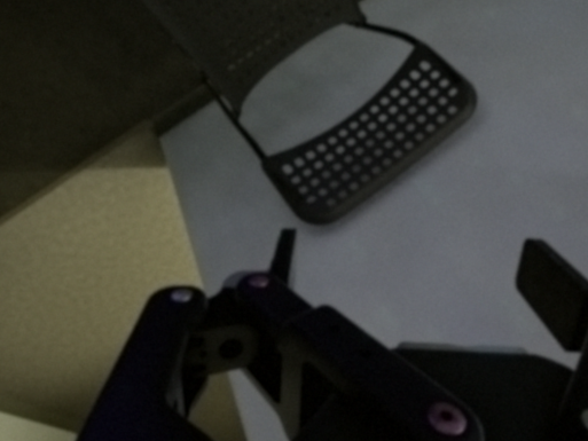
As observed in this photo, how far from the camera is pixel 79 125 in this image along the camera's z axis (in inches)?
46.22

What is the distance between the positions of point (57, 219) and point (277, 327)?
141.4 cm

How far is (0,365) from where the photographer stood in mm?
1572

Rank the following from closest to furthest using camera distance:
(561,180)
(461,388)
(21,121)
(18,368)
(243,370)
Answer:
(461,388) < (243,370) < (561,180) < (21,121) < (18,368)

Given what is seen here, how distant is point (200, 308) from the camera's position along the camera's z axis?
102 mm

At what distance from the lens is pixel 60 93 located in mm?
1108

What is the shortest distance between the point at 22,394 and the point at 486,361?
2015 millimetres

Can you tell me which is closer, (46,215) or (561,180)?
(561,180)

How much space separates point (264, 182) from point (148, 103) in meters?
0.572

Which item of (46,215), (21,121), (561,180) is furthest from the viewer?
(46,215)

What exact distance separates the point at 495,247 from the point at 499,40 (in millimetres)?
488

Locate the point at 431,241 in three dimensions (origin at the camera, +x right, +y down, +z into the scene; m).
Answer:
(0.201, 0.029, 0.583)

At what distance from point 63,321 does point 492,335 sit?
1.517 meters

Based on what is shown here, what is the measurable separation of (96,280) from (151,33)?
2.842 ft

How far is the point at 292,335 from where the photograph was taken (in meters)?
0.089

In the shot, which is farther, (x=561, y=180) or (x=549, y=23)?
(x=549, y=23)

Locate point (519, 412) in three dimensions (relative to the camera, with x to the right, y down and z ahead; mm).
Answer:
(42, 35, 76)

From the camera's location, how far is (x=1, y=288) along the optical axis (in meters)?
1.389

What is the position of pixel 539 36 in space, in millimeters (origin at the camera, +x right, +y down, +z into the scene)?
(472, -354, 726)

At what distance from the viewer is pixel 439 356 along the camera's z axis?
8.9cm

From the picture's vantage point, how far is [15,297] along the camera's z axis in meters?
1.427

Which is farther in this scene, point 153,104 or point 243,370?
point 153,104

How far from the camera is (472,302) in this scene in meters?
0.505
